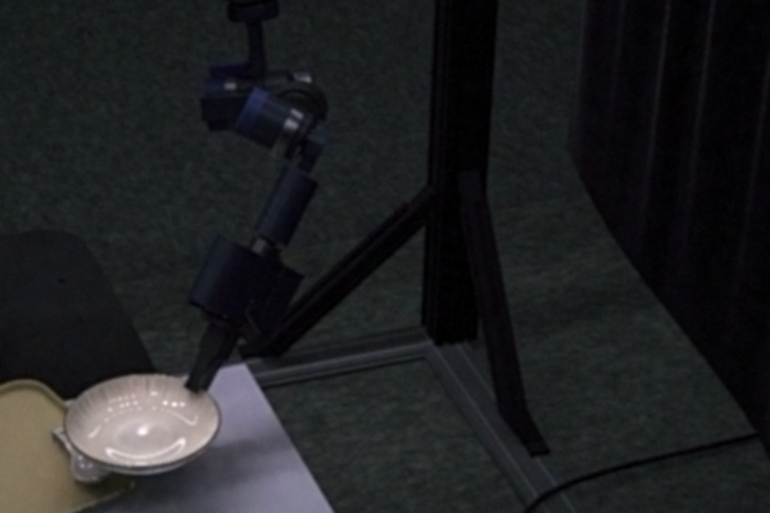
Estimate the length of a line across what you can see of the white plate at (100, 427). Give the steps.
Physical size ≈ 17.9 cm
Opposite edges: (63, 423), (220, 423)
Apparent size = 220 - 63 = 157 px
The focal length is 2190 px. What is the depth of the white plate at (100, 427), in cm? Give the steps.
Distance = focal length * physical size / apparent size = 2190 * 17.9 / 157 = 249.7 cm
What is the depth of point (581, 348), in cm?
385.7
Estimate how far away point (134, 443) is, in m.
2.52
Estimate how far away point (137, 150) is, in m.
4.41
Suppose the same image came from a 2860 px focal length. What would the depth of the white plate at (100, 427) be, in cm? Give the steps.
Distance = focal length * physical size / apparent size = 2860 * 17.9 / 157 = 326.1 cm
